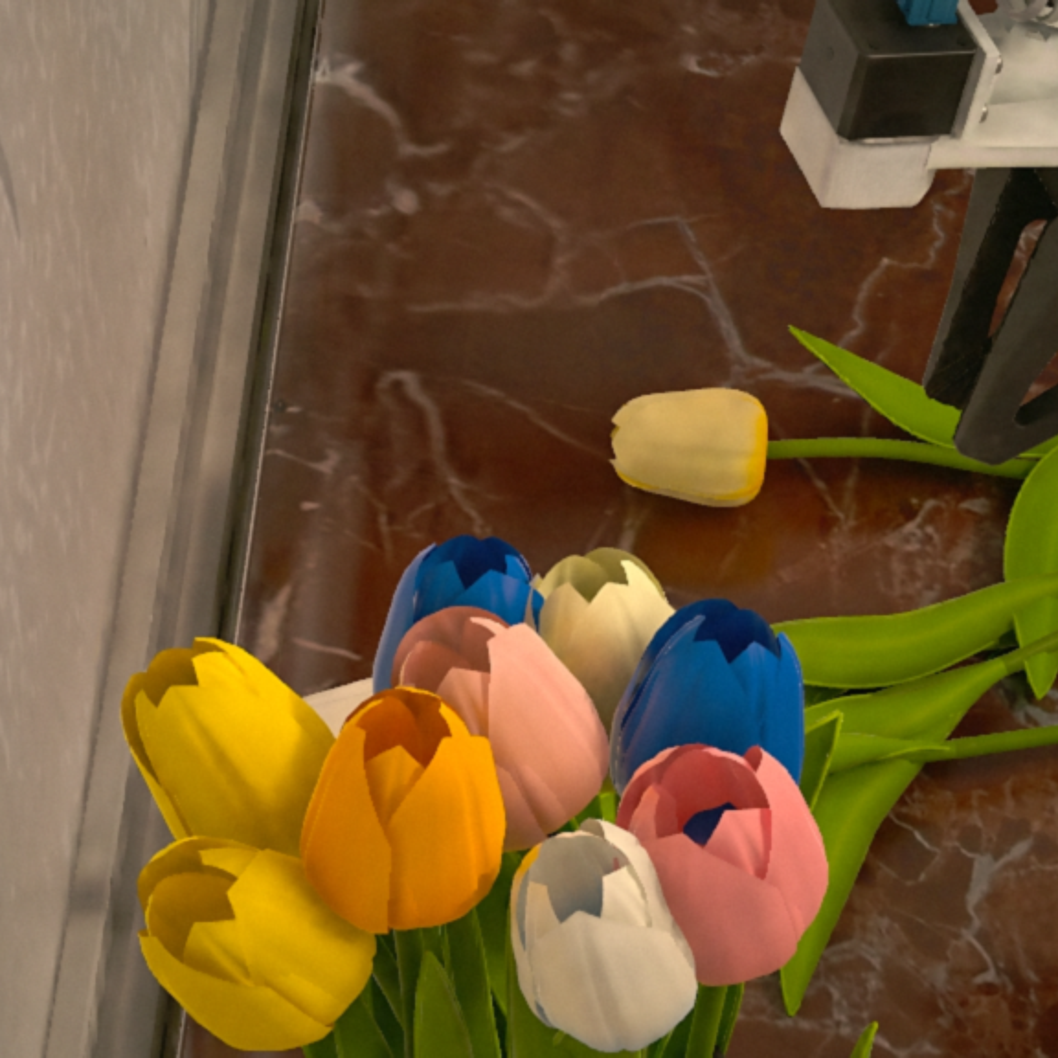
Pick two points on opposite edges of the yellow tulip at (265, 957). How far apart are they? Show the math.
Real size ~ 4.4 cm
Edges: (159, 851), (333, 1025)
Size in pixels = sqrt((333 - 159)**2 + (1025 - 851)**2) = 246 px
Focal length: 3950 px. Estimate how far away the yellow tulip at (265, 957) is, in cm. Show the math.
Distance = focal length * real size / size in pixels = 3950 * 4.4 / 246 = 70.7 cm
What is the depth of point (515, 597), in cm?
73.9
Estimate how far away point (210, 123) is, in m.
1.356
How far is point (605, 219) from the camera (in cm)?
128.0
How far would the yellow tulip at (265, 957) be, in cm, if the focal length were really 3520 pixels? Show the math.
Distance = focal length * real size / size in pixels = 3520 * 4.4 / 246 = 63.0 cm
